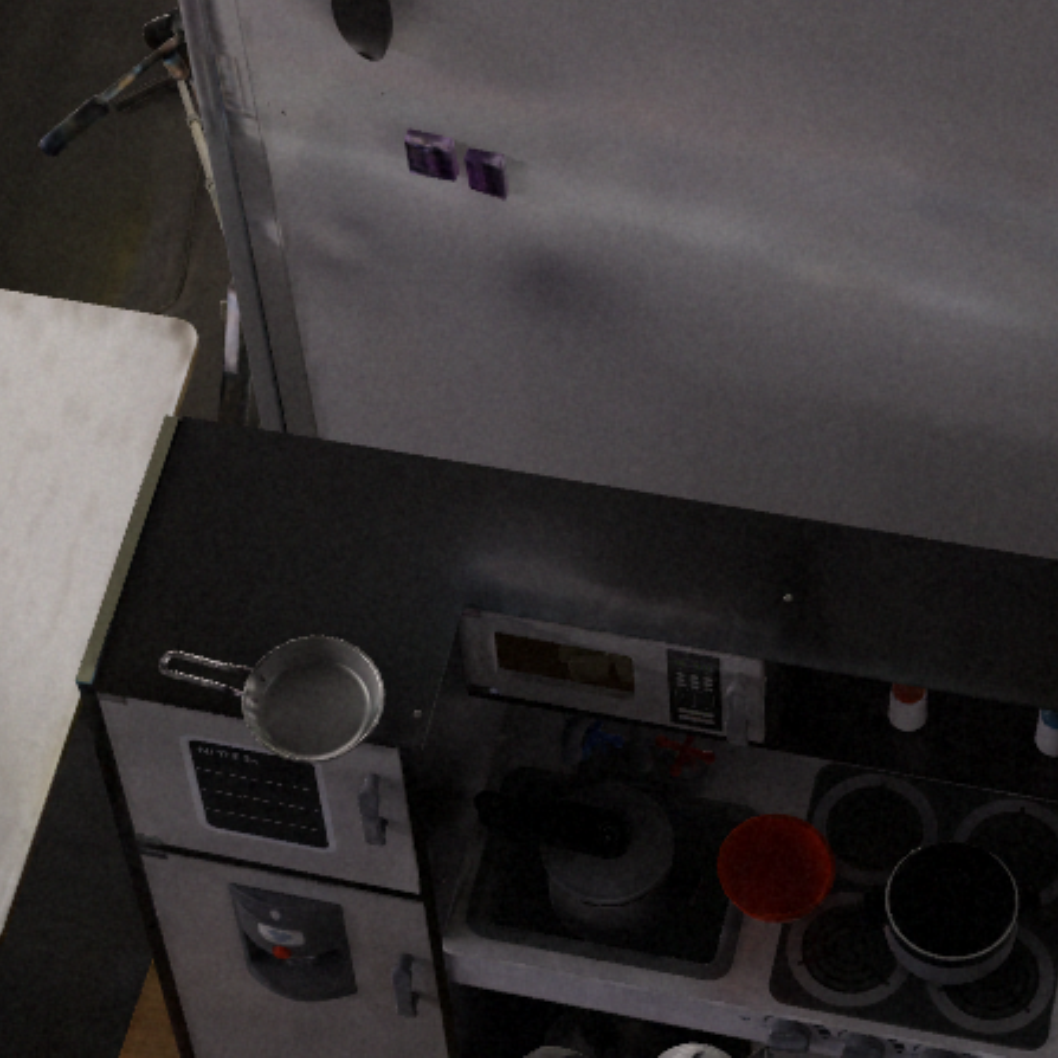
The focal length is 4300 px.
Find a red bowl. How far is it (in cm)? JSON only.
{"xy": [772, 857], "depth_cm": 402.9}
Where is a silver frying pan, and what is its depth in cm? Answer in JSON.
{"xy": [287, 697], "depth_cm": 374.3}
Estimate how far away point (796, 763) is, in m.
4.098
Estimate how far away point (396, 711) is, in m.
3.732
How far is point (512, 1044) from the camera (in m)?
4.428
